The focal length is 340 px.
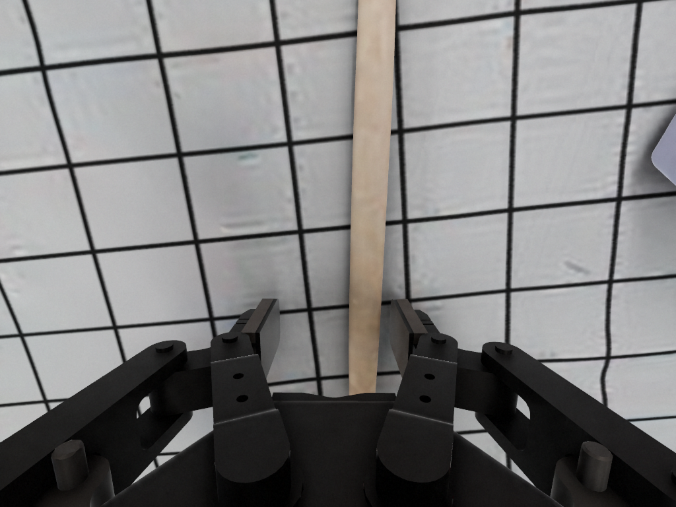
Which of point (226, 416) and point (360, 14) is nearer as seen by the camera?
point (226, 416)

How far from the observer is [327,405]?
0.263 ft

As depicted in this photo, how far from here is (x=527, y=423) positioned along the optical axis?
0.101 m

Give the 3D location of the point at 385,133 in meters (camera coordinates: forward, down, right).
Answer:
(0.130, -0.046, 0.018)

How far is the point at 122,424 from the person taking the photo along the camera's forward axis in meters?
0.082

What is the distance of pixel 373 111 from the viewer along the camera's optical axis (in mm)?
127

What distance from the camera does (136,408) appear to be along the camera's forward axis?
0.281 feet

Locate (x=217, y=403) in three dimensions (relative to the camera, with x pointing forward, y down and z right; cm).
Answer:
(7.2, 3.2, -2.5)

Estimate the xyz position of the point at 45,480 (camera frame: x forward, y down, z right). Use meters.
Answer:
(0.064, 0.043, -0.055)

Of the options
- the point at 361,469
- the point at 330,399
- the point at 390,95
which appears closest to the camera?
the point at 361,469

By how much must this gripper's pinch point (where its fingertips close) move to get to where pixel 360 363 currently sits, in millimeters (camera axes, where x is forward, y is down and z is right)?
(2, 19, 12)

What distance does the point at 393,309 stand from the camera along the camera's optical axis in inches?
5.80

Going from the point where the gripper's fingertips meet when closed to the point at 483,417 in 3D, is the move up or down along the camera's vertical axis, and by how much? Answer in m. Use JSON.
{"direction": "down", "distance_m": 0.020}

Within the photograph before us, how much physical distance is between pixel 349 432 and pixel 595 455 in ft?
0.156

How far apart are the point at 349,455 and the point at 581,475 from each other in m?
0.046

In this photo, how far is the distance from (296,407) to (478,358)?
2.46 inches

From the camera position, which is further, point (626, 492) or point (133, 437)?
point (133, 437)

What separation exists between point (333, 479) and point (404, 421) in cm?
1.6

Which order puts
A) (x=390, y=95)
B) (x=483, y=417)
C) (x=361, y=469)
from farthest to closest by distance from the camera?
1. (x=390, y=95)
2. (x=483, y=417)
3. (x=361, y=469)

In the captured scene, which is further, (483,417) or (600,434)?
(483,417)

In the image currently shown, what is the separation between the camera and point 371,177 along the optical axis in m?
0.133

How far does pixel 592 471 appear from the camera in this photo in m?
0.066

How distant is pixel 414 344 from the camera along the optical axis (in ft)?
0.388

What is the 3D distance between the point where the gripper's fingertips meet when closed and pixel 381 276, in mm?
30

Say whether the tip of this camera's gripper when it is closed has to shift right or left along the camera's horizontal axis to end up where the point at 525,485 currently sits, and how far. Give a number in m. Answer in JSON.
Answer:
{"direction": "right", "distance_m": 0.034}

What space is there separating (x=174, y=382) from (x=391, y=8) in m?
0.143
